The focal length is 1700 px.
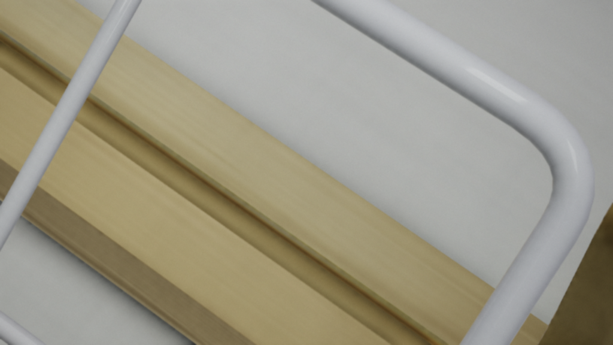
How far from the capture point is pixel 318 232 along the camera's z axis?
1.352ft

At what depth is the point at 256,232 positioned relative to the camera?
0.419 m

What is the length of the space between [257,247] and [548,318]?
7.9cm

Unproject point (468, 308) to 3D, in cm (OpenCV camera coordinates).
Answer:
(3.9, 3.2, 40.5)

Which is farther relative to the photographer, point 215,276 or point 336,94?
point 336,94

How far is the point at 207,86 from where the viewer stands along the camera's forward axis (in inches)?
18.30

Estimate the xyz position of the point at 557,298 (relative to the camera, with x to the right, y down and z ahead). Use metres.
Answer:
(0.065, 0.033, 0.439)

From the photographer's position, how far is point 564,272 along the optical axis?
1.451ft

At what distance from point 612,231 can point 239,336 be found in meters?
0.170

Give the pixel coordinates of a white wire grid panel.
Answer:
[527,274]

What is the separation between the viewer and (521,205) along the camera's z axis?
451 mm

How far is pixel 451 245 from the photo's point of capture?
0.445 meters

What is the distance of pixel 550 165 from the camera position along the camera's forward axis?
0.159 m

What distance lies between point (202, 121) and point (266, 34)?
0.055 metres

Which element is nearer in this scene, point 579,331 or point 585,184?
point 585,184

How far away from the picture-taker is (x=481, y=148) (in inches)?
18.02

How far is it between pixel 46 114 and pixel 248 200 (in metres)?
0.056

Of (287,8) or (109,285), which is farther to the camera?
(287,8)
